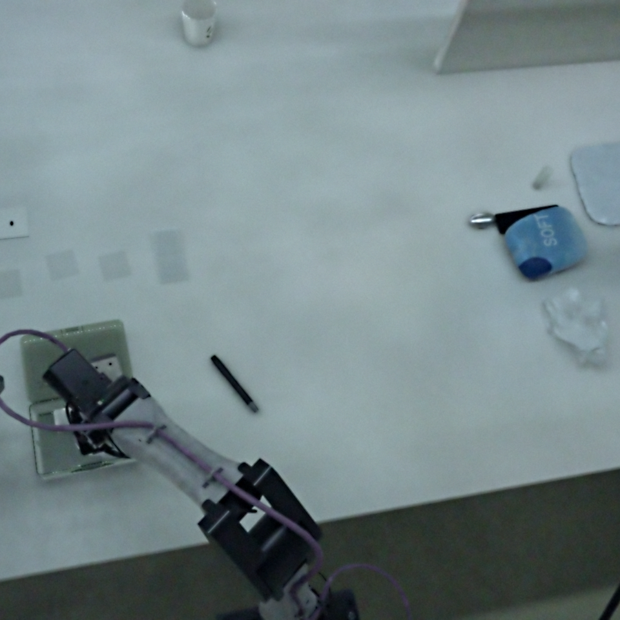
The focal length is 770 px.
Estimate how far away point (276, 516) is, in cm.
74.7
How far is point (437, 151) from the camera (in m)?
1.574
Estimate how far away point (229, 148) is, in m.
1.511
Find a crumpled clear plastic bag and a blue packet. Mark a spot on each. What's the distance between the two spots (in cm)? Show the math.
Crumpled clear plastic bag: at (576, 317), depth ≈ 139.7 cm
Blue packet: at (529, 248), depth ≈ 144.6 cm
Gap across the image ≈ 14.6 cm
Depth gap = 144.6 - 139.7 = 4.9 cm
Total distance = √(gap across the image² + depth gap²) = √(14.6² + 4.9²) = 15.4 cm
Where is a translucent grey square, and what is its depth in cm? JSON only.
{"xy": [10, 286], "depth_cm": 132.8}
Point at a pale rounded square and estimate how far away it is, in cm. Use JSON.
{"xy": [617, 192], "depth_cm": 157.6}
